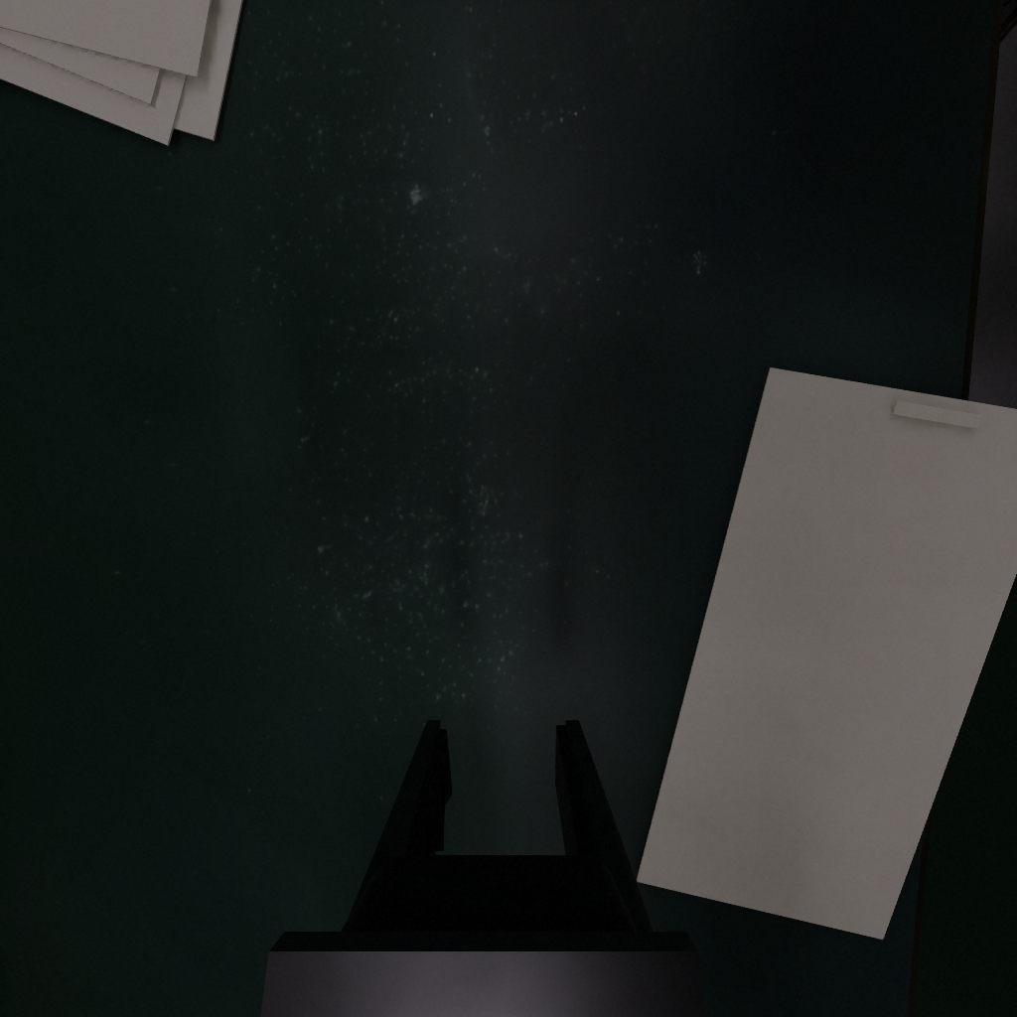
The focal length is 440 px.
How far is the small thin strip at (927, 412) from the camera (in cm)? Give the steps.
Actual size ≈ 2.8 cm
Opposite edges: (893, 407), (980, 422)
Apparent size = √((980 − 893)² + (422 − 407)²) = 88 px
Distance from the camera = focal length × actual size / apparent size = 440 × 2.8 / 88 = 14.0 cm
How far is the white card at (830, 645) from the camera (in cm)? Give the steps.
Actual size ≈ 10.1 cm
Opposite edges: (705, 613), (976, 684)
Apparent size = √((976 − 705)² + (684 − 613)²) = 280 px
Distance from the camera = focal length × actual size / apparent size = 440 × 10.1 / 280 = 15.9 cm
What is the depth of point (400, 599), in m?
0.177
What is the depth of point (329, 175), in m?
0.158
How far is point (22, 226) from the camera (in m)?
0.169
